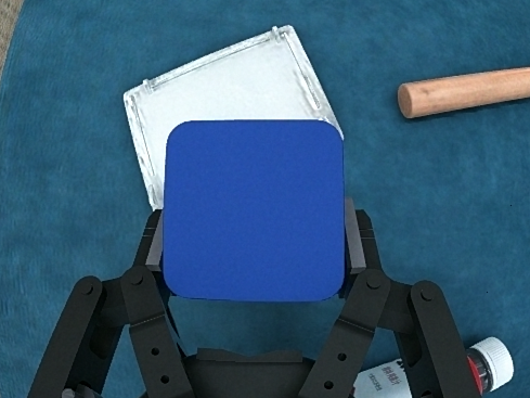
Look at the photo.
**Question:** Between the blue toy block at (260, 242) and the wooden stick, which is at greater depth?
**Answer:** the wooden stick

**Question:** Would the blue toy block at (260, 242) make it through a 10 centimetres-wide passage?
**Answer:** yes

